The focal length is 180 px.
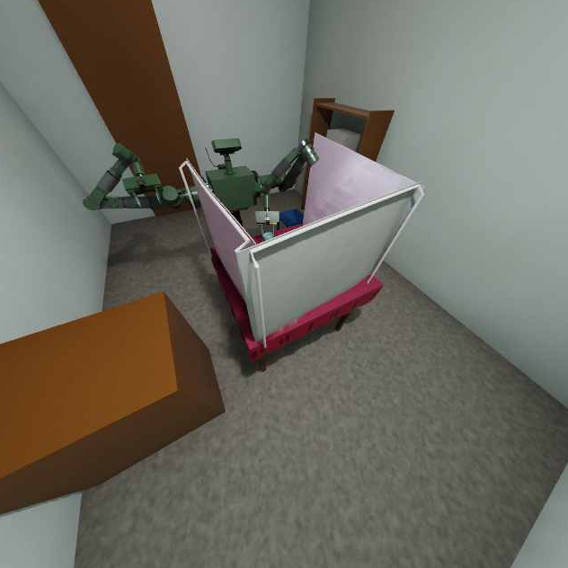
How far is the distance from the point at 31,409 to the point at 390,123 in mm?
3068

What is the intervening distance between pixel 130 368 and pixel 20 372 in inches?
15.56

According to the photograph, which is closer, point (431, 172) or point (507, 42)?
point (507, 42)

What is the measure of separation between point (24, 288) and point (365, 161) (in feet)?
7.169

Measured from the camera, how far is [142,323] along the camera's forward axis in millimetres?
823

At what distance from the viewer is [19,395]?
635 mm

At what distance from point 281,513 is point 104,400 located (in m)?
1.159

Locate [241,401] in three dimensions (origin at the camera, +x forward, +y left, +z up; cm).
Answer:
(136.6, 32.3, -88.0)

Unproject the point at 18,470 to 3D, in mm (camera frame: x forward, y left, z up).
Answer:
(528, 773, -541)

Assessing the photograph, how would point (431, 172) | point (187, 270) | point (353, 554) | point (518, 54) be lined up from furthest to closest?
point (187, 270) > point (431, 172) > point (518, 54) > point (353, 554)

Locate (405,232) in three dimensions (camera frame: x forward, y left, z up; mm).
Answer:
(2057, -1389, 597)

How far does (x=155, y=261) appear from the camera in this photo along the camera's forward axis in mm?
2249

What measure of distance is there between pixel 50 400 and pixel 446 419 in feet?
7.295

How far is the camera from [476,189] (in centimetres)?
144.6

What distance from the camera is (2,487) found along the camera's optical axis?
1.814 feet

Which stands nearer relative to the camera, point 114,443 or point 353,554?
point 114,443

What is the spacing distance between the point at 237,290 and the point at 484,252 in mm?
2063

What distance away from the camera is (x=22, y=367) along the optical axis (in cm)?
69.2

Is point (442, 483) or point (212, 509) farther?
point (442, 483)

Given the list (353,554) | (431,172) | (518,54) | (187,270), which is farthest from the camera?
(187,270)

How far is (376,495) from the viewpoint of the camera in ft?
3.592

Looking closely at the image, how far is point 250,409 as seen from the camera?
1337mm

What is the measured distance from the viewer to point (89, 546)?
94.1 centimetres
